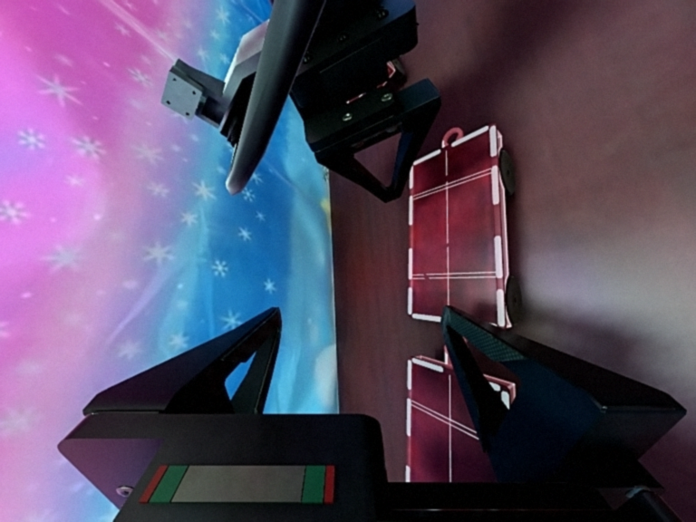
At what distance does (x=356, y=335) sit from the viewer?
318 mm

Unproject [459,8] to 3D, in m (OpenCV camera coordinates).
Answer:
(0.126, -0.285, 0.251)

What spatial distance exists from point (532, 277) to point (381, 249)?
164 mm

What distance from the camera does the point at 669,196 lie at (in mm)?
128

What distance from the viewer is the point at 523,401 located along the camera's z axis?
76 millimetres

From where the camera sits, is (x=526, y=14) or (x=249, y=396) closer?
(x=249, y=396)

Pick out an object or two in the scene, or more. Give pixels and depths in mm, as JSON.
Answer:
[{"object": "red toy carriage", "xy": [476, 184], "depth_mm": 170}]

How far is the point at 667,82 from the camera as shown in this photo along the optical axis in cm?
13.3

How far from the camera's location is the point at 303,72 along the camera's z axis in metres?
0.10

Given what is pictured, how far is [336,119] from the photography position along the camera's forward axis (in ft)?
0.37

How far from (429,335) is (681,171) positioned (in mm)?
196

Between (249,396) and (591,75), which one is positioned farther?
(591,75)

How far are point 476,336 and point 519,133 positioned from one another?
19.3 centimetres

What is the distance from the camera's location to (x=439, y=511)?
4.2cm

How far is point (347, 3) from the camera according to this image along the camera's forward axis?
104 mm

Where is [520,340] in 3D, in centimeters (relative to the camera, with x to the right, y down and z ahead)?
(6.6, 3.0, 8.5)

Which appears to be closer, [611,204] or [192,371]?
[192,371]

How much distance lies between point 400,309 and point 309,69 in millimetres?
232
